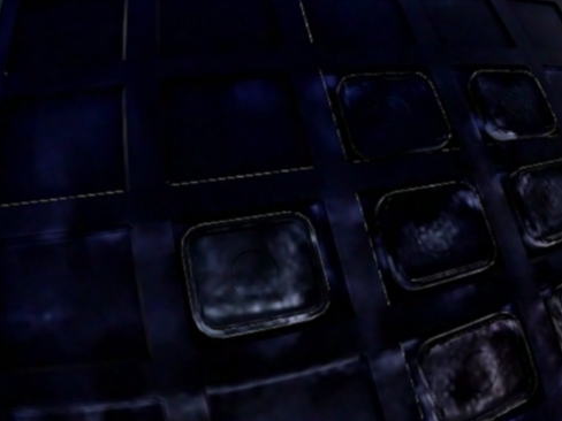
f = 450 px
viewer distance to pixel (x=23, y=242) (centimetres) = 15.0
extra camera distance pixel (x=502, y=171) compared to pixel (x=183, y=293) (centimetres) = 4.3
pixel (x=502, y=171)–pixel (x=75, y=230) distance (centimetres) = 19.0
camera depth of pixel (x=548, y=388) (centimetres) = 15.8
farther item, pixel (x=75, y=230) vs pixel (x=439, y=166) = pixel (x=439, y=166)
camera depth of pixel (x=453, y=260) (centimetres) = 17.1
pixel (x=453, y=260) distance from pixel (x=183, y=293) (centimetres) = 10.6
